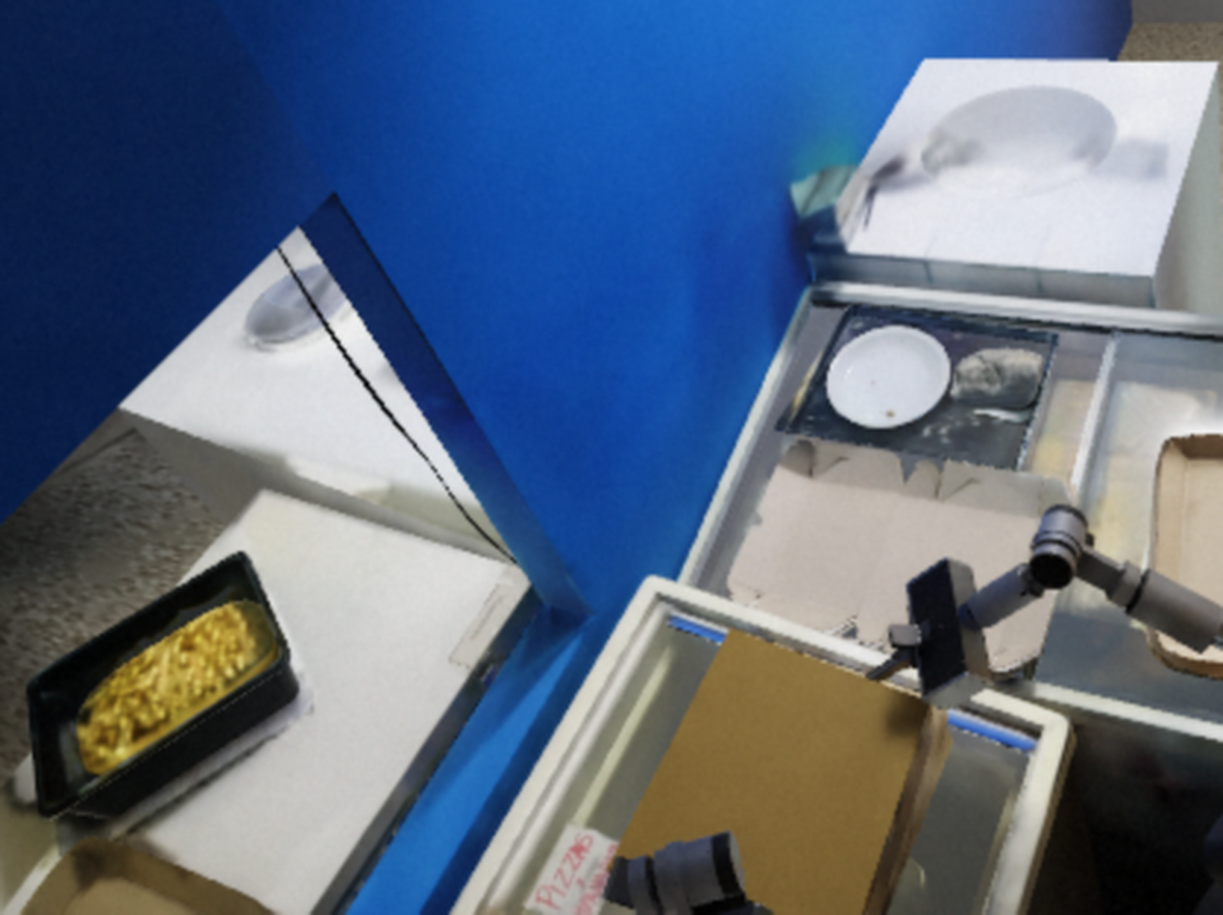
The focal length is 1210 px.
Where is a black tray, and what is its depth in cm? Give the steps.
Location: (954, 426)
Opposite edges: (812, 364), (1040, 402)
Apparent size = √((1040 - 812)² + (402 - 364)²) = 231 px
Physical size ≈ 40.4 cm
Distance from the camera = focal length · physical size / apparent size = 1210 · 40.4 / 231 = 211.6 cm
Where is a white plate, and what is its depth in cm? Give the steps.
Location: (887, 382)
Opposite edges: (827, 376), (949, 376)
Apparent size = 949 - 827 = 122 px
Physical size ≈ 21.3 cm
Distance from the camera = focal length · physical size / apparent size = 1210 · 21.3 / 122 = 211.3 cm
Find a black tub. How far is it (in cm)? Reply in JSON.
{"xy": [51, 717], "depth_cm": 186.2}
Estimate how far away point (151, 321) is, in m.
1.121
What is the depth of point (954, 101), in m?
2.510
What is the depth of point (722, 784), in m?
1.464
